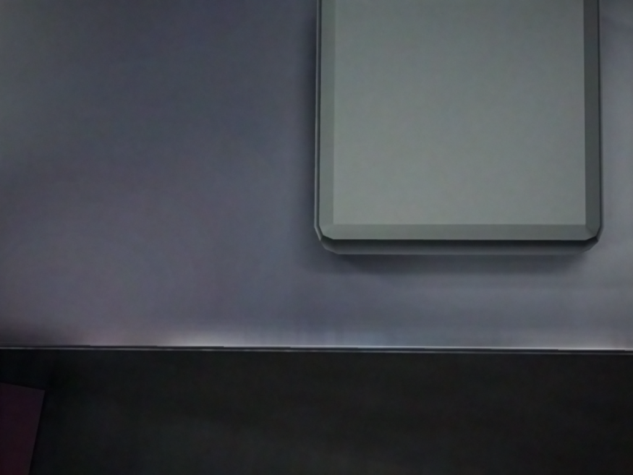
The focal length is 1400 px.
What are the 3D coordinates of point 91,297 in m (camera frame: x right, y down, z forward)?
(-0.097, 0.026, 0.603)

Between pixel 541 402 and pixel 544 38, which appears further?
pixel 541 402

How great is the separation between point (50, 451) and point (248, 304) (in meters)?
0.830

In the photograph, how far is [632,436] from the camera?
134.3cm

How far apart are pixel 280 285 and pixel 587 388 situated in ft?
2.667

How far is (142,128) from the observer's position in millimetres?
610

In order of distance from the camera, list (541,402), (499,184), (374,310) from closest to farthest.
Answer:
(499,184) → (374,310) → (541,402)

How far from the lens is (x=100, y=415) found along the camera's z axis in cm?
137.5

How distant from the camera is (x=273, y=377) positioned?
1370mm

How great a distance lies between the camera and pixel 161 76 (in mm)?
612

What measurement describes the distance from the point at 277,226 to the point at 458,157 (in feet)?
0.301

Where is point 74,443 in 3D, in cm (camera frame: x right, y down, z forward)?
(-23.8, 20.2, 137.3)

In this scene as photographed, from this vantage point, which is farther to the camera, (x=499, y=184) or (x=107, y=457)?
(x=107, y=457)

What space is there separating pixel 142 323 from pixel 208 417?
2.565 feet

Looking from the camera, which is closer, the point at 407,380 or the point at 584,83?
the point at 584,83

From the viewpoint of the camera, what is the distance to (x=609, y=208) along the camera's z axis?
1.939 feet

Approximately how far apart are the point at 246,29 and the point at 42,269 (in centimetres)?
13.7

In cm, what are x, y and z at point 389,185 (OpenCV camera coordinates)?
(2.9, -2.0, 55.3)

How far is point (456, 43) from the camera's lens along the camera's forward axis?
0.558 m

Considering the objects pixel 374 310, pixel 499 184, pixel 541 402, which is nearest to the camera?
pixel 499 184

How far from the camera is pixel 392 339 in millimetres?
591

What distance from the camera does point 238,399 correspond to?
1369 millimetres

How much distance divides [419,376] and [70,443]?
13.72 inches
